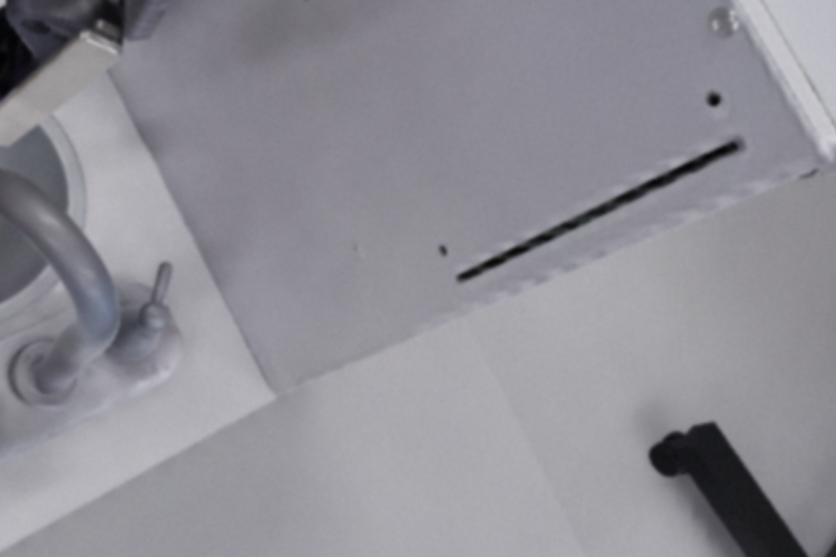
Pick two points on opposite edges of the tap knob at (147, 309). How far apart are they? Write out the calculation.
True span: about 5.9 cm
Opposite edges: (119, 358), (172, 267)
Span in pixels = sqrt((172 - 119)^2 + (358 - 267)^2) = 105 px
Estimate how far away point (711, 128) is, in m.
0.302
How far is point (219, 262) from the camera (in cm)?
59.5
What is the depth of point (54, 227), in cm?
40.1
